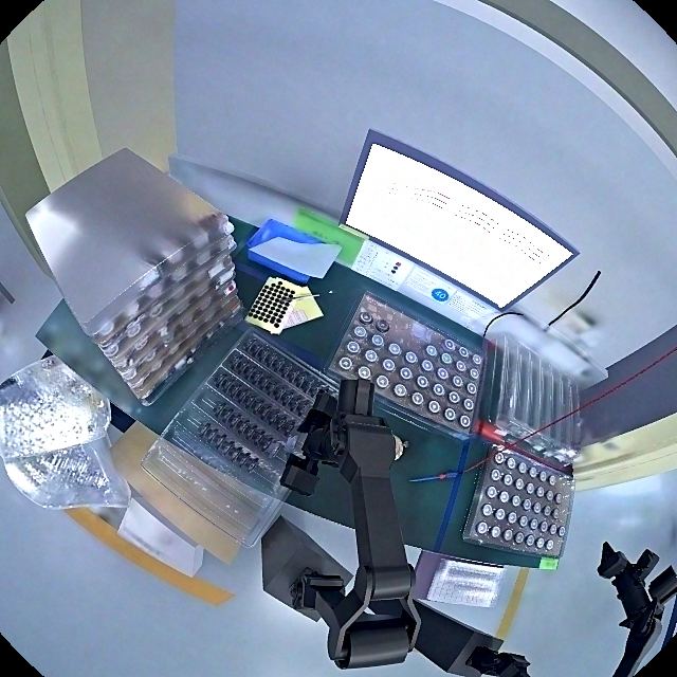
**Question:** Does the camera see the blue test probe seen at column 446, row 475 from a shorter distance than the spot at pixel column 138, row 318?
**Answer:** nope

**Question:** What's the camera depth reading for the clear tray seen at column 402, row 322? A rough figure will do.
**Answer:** ~33 in

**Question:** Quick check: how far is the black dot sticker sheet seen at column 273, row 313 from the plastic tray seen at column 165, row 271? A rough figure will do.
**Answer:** ~15 in

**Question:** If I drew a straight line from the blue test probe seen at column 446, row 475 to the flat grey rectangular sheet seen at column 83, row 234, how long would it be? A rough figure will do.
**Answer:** ~37 in

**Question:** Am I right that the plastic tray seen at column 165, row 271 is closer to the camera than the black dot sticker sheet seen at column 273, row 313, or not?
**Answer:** yep

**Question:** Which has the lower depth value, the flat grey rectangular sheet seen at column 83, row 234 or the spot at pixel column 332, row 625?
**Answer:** the spot at pixel column 332, row 625

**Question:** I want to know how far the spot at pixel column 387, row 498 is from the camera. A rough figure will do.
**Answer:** ~12 in

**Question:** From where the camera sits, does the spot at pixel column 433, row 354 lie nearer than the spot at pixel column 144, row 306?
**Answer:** nope

